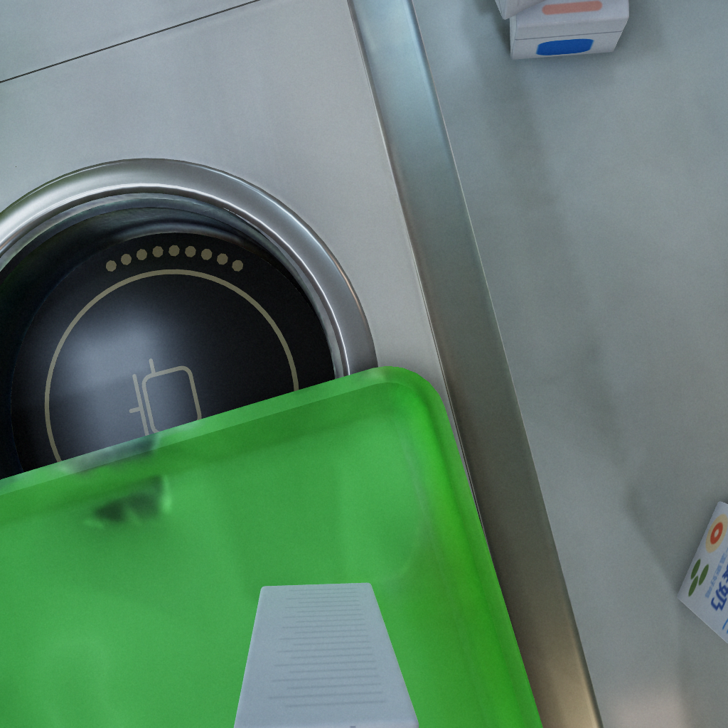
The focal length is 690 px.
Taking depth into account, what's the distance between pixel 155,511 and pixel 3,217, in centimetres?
Between pixel 155,511 and pixel 3,217, the distance is 16.5 centimetres.
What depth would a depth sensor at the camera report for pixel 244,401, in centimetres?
From where the picture was taken, pixel 244,401 is about 36.7 centimetres away.
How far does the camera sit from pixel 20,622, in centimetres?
Seen from the camera, pixel 20,622 lies at a depth of 33.1 centimetres.
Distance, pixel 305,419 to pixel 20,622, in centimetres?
Between pixel 305,419 and pixel 20,622, the distance is 17.1 centimetres.
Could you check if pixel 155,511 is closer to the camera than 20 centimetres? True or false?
false
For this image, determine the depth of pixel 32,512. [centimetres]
From the lens, pixel 32,512 is about 33.0 centimetres away.
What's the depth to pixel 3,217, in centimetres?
The scene depth at pixel 3,217 is 34.3 centimetres.
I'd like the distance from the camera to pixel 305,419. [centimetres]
In camera coordinates, pixel 305,419 has a depth of 31.0 centimetres.
